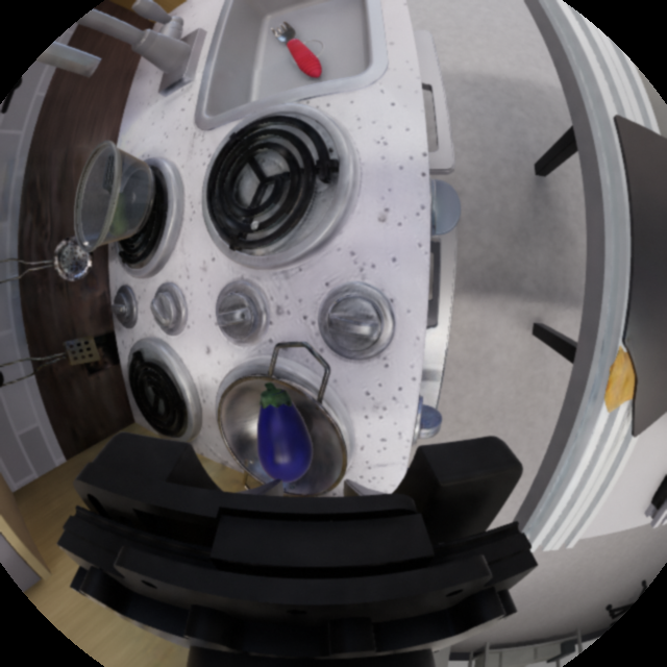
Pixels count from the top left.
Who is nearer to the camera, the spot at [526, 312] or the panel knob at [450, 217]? panel knob at [450, 217]
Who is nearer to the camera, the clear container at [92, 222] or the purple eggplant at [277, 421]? purple eggplant
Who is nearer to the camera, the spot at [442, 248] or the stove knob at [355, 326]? stove knob at [355, 326]
